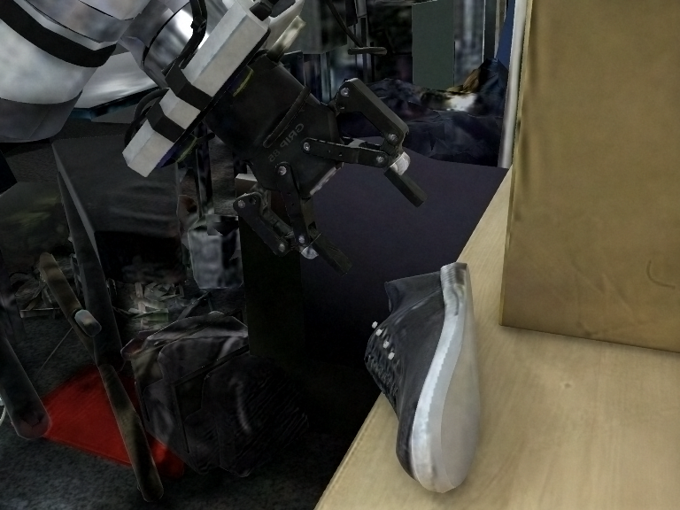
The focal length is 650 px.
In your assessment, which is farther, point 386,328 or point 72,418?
point 72,418

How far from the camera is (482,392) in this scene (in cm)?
48.4

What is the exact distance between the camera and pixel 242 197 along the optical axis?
51.7cm

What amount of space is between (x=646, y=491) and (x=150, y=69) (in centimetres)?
43.7

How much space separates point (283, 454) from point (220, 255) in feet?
2.672

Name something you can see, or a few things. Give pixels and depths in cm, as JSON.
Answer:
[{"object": "sneaker", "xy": [413, 370], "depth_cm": 40.2}]

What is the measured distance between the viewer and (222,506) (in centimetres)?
154.3

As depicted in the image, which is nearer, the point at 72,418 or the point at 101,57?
the point at 101,57

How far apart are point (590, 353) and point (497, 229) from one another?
25.9cm

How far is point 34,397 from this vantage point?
183.0 centimetres

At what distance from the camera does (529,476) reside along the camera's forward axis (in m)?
0.406

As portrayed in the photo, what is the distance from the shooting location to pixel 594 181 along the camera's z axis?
479 millimetres

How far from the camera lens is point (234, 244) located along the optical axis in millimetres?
2259

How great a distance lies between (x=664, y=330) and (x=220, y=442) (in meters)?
1.271

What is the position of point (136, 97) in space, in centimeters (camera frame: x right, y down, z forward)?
(-57.4, -44.4, 183.2)

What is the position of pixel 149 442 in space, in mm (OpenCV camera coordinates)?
(-513, 504, 1746)

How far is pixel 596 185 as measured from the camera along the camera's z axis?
0.480 m

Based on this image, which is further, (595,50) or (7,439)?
(7,439)
